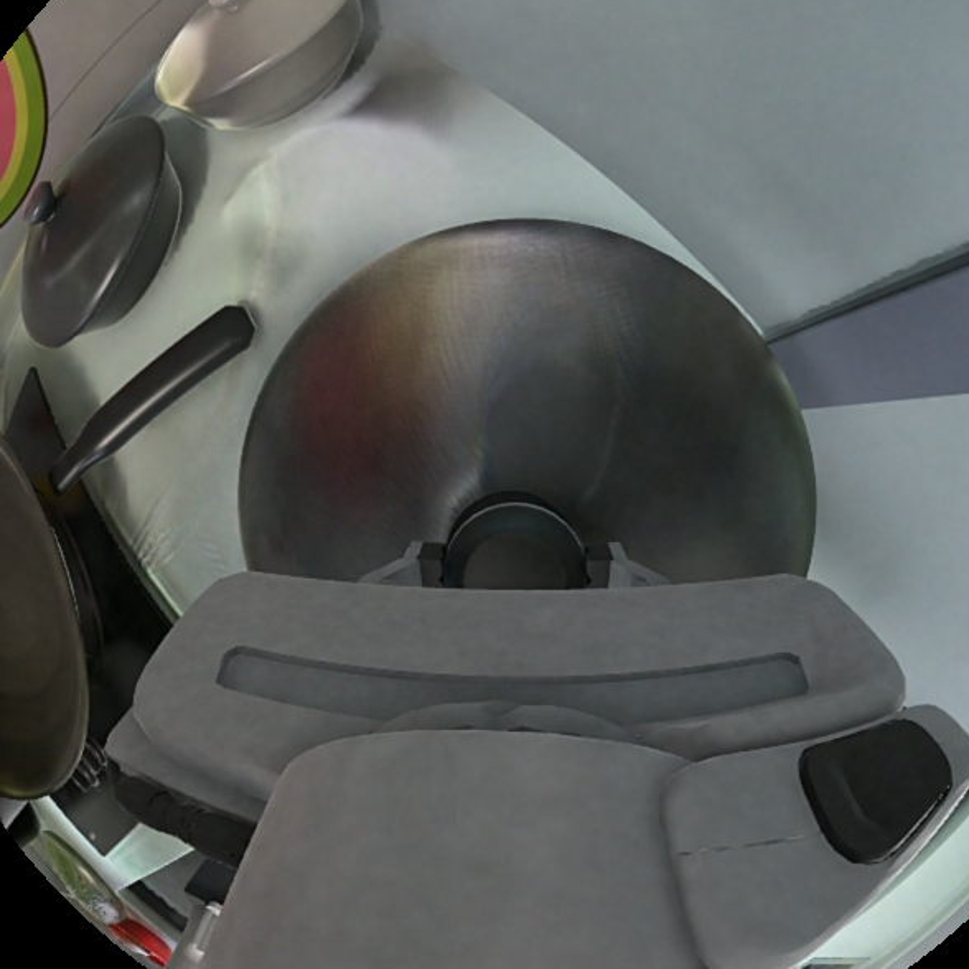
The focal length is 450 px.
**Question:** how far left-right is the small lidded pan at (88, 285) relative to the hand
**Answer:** About 12.4 inches left, I think.

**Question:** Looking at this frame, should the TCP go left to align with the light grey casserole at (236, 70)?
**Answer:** yep

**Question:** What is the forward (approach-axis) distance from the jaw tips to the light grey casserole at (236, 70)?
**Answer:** Looks like 3.1 inches.

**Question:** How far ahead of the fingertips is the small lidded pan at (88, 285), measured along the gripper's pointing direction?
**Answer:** That'd be 2.4 inches.

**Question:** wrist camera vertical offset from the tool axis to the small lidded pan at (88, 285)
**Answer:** Nudge it 5.9 inches up.

